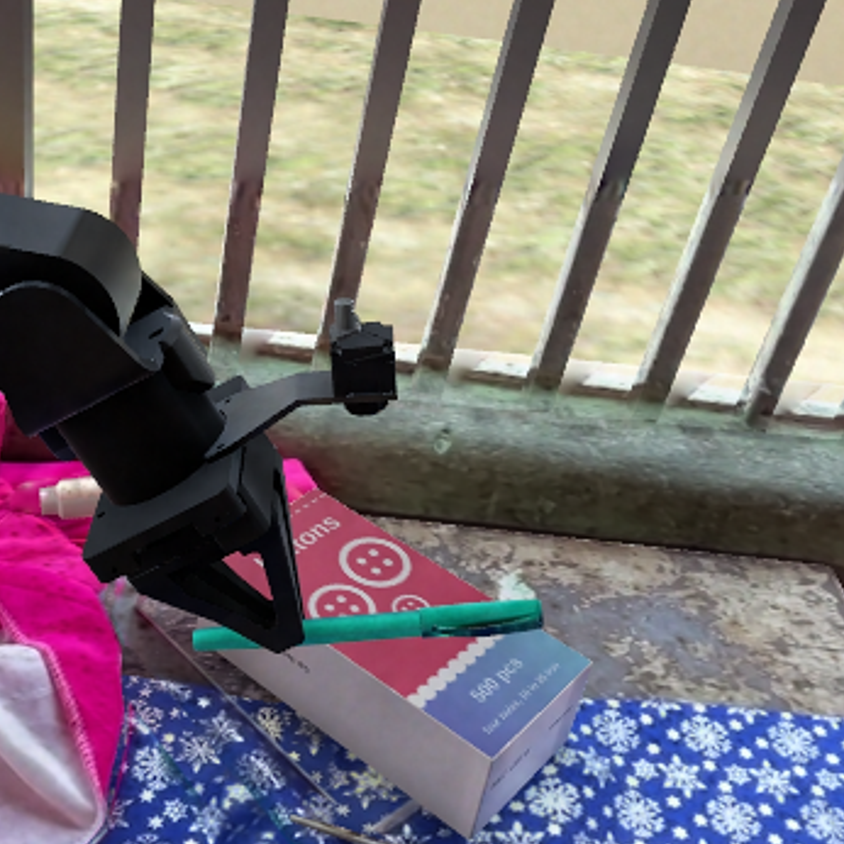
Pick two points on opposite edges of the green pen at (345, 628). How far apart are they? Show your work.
True size ≈ 5.1 cm
Opposite edges: (305, 632), (421, 623)
Size in pixels = √((421 − 305)² + (632 − 623)²) = 116 px
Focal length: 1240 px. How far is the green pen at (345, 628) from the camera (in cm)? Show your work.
Depth = focal length × true size ÷ size in pixels = 1240 × 5.1 ÷ 116 = 54.5 cm
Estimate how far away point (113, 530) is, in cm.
47.2
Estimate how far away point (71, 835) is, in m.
0.55
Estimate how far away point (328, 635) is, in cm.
53.4
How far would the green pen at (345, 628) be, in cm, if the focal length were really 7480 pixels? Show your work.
Depth = focal length × true size ÷ size in pixels = 7480 × 5.1 ÷ 116 = 328.9 cm
